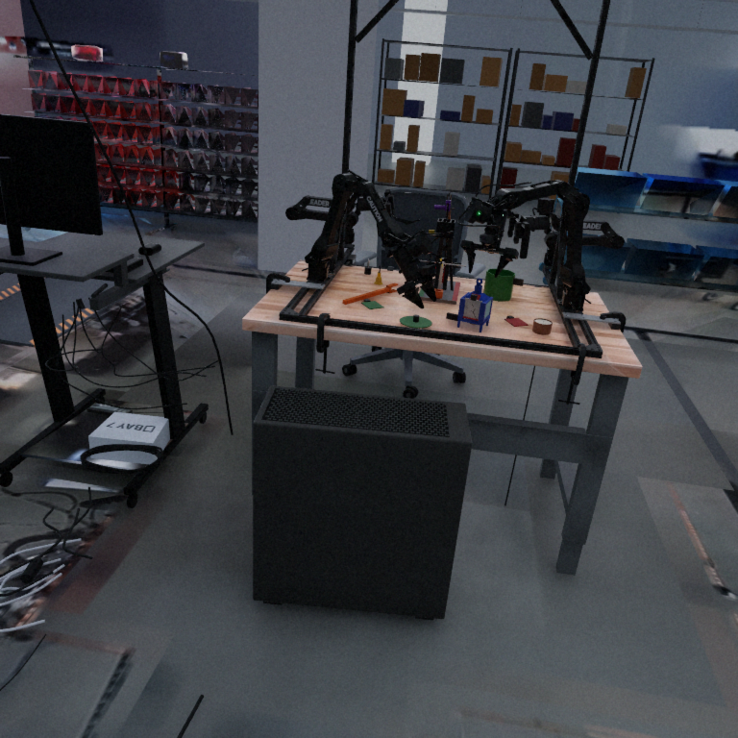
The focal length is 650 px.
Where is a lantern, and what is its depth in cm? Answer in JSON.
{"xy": [479, 288], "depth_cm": 204.4}
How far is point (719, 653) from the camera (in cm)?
200.8
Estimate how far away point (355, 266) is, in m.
2.678
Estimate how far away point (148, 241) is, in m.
2.767
